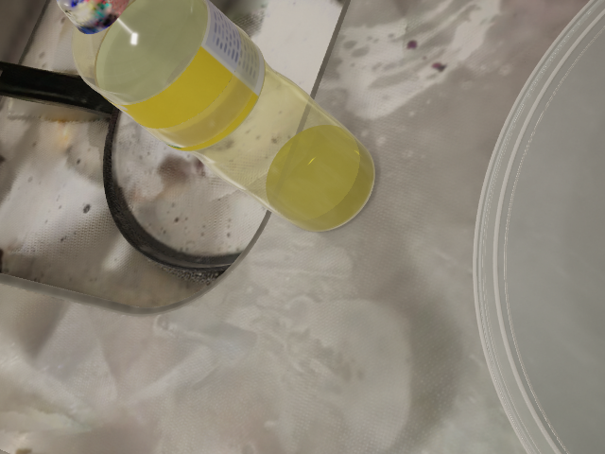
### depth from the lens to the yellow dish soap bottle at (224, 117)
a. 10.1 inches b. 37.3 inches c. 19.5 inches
c

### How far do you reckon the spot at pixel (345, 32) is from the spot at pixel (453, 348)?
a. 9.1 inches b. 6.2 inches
a

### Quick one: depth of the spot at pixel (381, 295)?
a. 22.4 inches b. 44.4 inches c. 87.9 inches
a

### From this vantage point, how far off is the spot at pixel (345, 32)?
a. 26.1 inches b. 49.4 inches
a

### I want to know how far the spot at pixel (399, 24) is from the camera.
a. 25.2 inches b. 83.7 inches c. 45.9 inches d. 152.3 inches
a

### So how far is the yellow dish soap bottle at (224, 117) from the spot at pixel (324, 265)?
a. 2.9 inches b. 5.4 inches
b

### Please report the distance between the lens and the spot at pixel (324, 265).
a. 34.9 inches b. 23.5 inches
b

